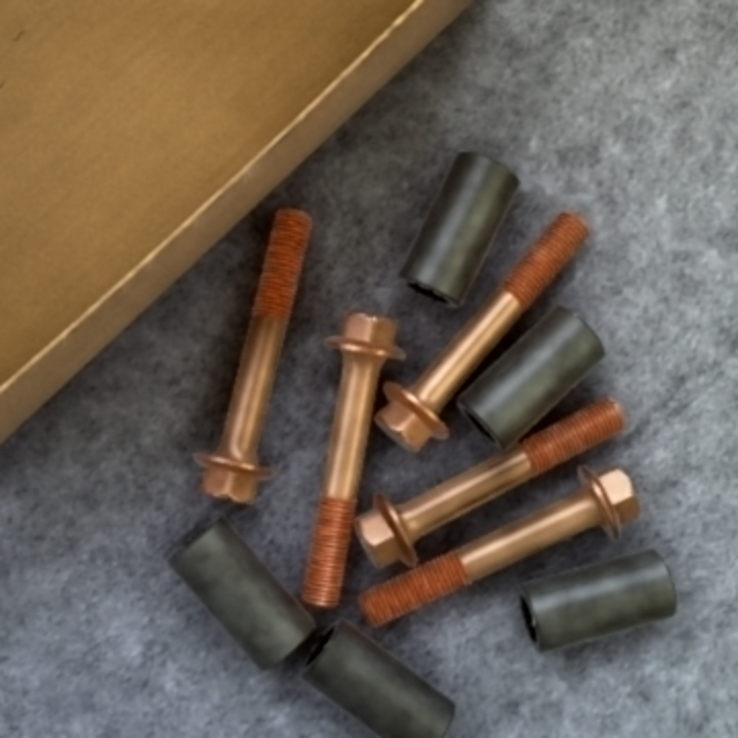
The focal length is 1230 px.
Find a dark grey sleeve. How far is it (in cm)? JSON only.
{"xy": [238, 579], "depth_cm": 29.4}
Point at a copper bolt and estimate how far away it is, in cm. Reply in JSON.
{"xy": [283, 253], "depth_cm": 30.5}
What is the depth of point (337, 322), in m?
0.32
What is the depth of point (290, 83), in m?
0.32
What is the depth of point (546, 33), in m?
0.32
